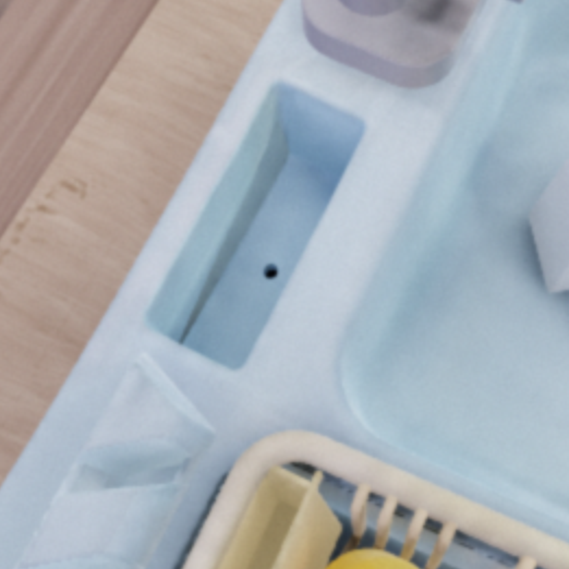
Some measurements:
- How far does the camera sit from the point at (306,158)?
- 26.3cm
- please estimate depth for the point at (443,480)
- 17.5cm
- What distance is the point at (369,249) from the camera at?
- 20.7cm
- I need to know if the point at (356,443) is closer than 13cm to the camera. (yes/no)
- No
- Depth reading at the point at (428,162)?
- 22.1cm
- From this vantage point, how far off is the point at (125,352)?
- 20.0cm
